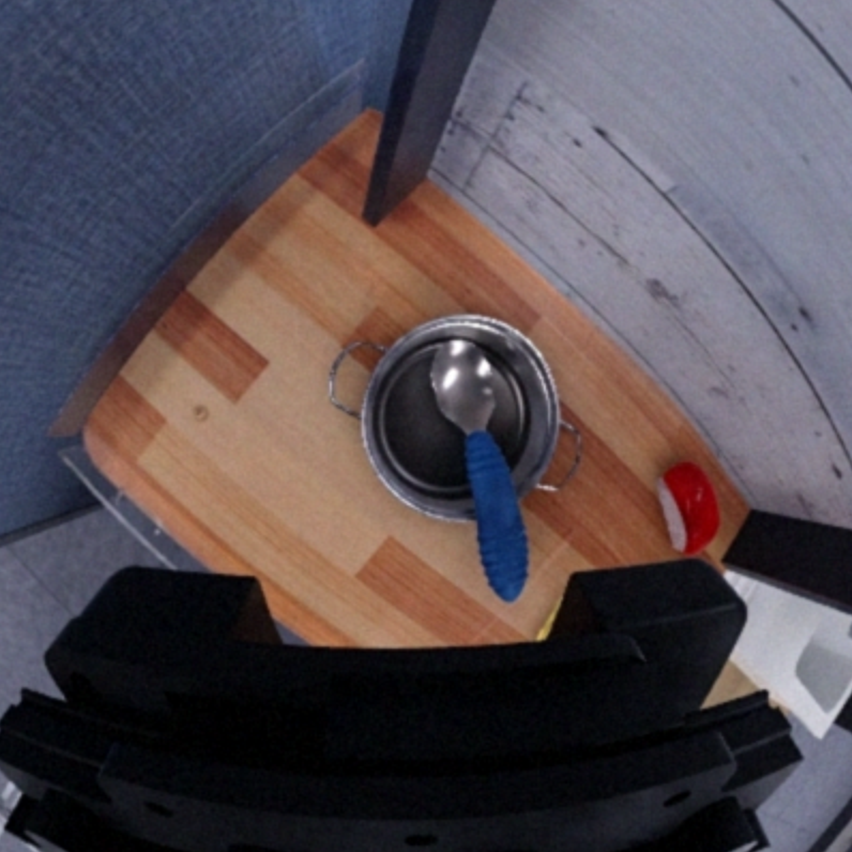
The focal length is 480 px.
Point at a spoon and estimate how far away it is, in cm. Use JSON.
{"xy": [463, 375], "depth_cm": 25.1}
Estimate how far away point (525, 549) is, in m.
0.214
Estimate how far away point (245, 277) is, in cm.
24.3
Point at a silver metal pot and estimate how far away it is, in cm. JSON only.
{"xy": [424, 448], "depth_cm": 25.2}
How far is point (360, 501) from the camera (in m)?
0.250
